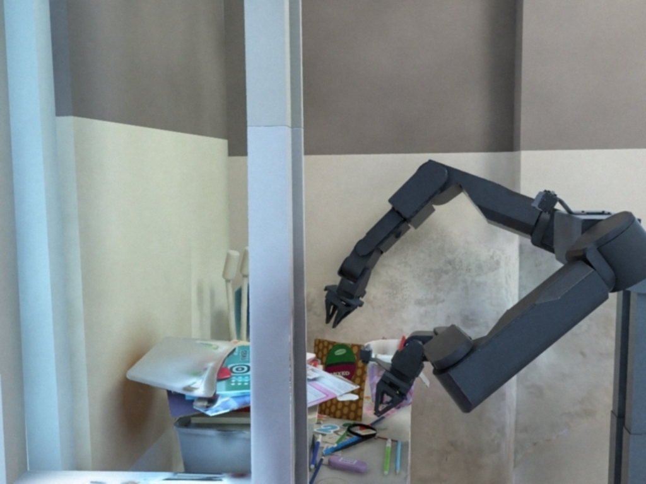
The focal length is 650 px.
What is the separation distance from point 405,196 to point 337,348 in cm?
43.5

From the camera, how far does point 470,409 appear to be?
112.6cm

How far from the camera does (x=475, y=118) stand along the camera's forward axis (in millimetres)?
1835

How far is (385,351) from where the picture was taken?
175.7 cm

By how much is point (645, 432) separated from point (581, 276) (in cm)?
45.7

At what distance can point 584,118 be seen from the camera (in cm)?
167.5

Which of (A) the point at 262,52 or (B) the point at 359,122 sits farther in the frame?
(B) the point at 359,122

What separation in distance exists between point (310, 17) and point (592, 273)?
1.132 m

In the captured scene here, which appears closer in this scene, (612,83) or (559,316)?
(559,316)

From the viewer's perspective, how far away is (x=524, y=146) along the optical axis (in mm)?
1704

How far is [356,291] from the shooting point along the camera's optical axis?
1.740 meters

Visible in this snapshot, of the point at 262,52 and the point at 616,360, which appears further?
the point at 616,360

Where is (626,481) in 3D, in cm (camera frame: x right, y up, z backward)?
(65.0, -51.3, -138.5)

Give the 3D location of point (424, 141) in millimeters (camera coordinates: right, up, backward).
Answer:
(291, 290, -1862)

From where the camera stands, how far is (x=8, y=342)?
3.402 ft

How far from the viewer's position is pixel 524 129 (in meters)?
1.699

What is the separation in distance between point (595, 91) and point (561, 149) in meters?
0.168
